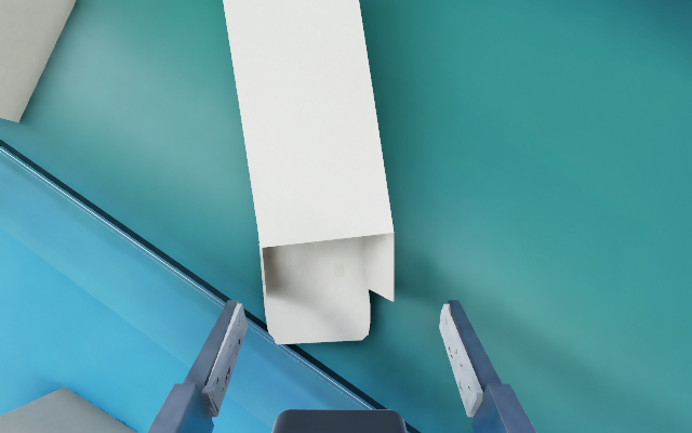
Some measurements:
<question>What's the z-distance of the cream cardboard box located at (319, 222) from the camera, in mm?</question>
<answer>150 millimetres.</answer>
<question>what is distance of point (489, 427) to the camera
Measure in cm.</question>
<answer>9.5 centimetres.</answer>
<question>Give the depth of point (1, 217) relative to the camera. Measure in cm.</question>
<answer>21.7 centimetres.</answer>
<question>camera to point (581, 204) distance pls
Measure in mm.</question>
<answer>174 millimetres.</answer>
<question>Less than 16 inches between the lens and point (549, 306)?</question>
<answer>Yes.</answer>
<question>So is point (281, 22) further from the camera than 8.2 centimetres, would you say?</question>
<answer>Yes.</answer>
